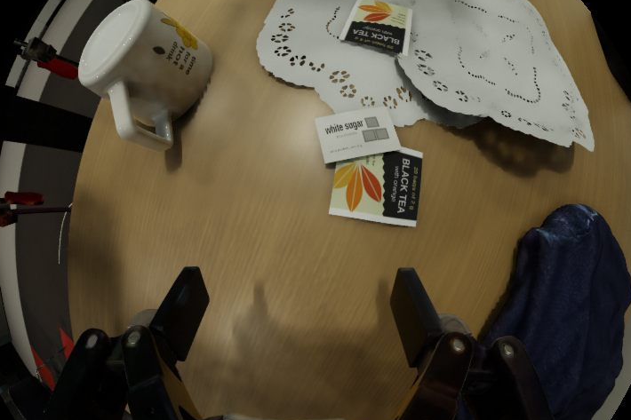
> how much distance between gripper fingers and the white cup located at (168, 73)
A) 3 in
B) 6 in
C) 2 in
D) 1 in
B) 6 in
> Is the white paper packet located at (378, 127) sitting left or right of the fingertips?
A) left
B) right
B) right
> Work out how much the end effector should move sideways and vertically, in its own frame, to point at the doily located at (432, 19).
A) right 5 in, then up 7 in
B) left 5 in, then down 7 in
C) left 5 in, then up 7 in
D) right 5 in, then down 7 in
A) right 5 in, then up 7 in
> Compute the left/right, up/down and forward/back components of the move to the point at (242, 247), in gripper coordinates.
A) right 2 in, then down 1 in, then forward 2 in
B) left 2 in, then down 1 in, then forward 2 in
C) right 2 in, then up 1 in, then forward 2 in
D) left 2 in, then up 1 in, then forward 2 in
B) left 2 in, then down 1 in, then forward 2 in
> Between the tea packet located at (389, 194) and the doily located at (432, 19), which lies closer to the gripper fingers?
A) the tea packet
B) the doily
A) the tea packet
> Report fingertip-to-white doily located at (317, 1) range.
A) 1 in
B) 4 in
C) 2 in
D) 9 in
D) 9 in
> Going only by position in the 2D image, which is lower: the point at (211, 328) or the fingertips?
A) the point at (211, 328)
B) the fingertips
A) the point at (211, 328)
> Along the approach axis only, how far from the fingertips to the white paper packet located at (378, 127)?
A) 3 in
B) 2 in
A) 3 in
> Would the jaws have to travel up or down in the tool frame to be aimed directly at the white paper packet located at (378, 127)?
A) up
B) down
A) up
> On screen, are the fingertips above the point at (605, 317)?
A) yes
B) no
A) yes
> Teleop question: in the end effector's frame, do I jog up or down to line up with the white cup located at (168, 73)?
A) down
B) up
B) up
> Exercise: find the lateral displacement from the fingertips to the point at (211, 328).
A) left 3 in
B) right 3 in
A) left 3 in
